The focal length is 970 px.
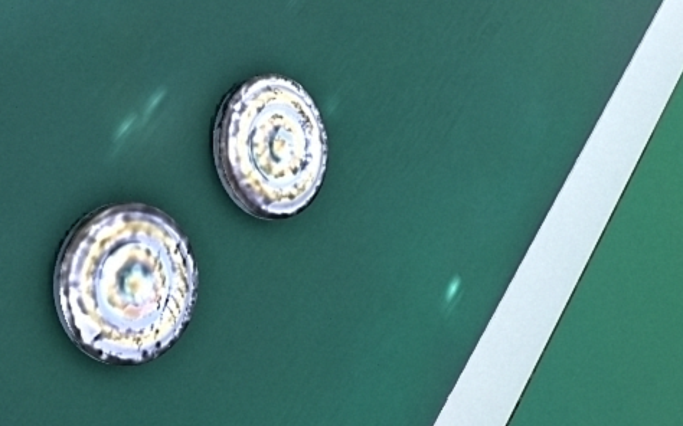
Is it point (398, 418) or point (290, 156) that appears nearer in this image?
point (290, 156)

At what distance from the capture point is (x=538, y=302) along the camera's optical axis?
431 mm

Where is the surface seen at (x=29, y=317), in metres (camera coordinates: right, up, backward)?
(-0.085, -0.028, -0.257)

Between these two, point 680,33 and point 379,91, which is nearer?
point 379,91

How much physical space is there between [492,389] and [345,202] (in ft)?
0.375

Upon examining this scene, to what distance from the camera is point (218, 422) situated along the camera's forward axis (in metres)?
0.303

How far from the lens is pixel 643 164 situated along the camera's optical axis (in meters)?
0.498

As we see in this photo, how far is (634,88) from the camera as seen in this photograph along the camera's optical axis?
0.495 metres

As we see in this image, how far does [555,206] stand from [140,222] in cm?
22.6

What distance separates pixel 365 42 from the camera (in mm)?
357

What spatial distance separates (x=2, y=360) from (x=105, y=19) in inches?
3.99

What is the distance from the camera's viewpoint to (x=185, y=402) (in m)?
0.294

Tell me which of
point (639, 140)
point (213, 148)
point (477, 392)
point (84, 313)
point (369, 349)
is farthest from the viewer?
point (639, 140)

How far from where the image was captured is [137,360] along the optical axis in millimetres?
274

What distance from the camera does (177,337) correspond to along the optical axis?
28.5cm

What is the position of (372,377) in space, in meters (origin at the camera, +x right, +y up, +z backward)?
(0.011, -0.060, -0.355)

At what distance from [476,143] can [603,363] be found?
137 mm
